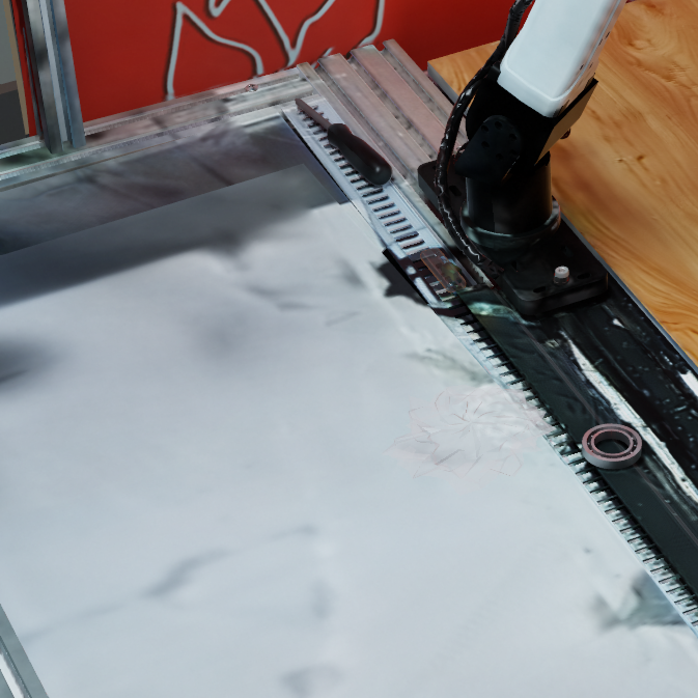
[request] Give your best guess for how wide the ball bearing is. Use centimetres.
[reply] Just about 4 cm.
[request] How far away does the black screwdriver sit from the point where this was shot, in centimetres?
[reply] I'd say 222 cm.
[request] How far is it from the ball bearing located at (588, 440) over to the black screwdriver located at (364, 154), in centimetres?
[reply] Approximately 38 cm.
